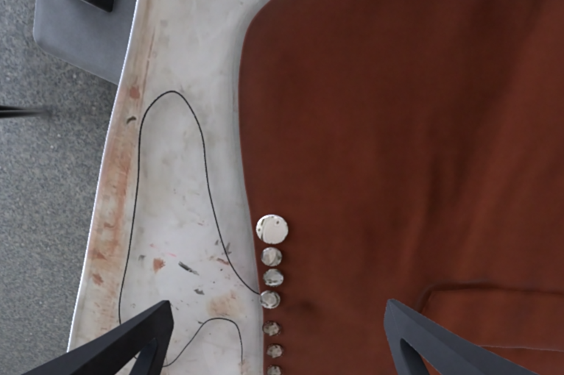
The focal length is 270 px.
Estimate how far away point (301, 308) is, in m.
0.190
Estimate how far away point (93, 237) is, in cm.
17.8
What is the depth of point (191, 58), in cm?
13.8
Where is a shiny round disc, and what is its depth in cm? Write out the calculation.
Position in the image: (269, 231)
Opposite edges: (261, 218), (283, 240)
Size in pixels = sqrt((283 - 261)^2 + (240 - 218)^2) = 31 px
True size: about 1.9 cm
Distance = focal length * true size / size in pixels = 270 * 1.9 / 31 = 16.5 cm
